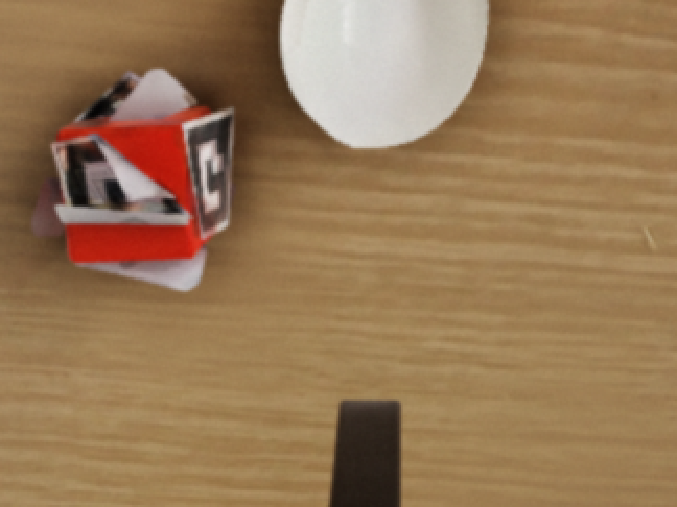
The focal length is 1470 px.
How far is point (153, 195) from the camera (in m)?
0.311
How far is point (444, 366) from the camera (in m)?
0.362
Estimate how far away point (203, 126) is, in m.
0.324
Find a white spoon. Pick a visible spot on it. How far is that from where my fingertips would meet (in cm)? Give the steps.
Where the fingertips would meet: at (673, 457), depth ~ 17.3 cm
White spoon: at (414, 5), depth ~ 33.6 cm
Ahead = object depth - fingertip depth = 33.6 - 17.3 = 16.3 cm
Right of the fingertips ~ -3.2 cm
Down from the fingertips ~ -8.4 cm
Total distance = sqrt(ahead**2 + right**2 + down**2) = sqrt(16.3**2 + (-3.2)**2 + (-8.4)**2) = 18.6 cm
